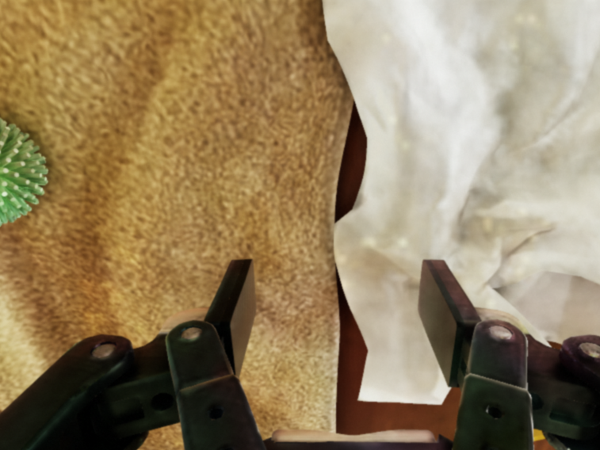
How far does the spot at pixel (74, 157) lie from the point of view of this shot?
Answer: 6.3 inches, roughly.
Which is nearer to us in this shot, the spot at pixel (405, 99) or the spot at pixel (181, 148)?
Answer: The spot at pixel (405, 99) is closest.
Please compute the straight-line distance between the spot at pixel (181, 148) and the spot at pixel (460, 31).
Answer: Best guess: 4.0 inches.
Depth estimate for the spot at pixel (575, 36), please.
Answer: Around 5.0 inches.
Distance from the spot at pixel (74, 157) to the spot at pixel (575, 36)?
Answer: Estimated: 7.0 inches.
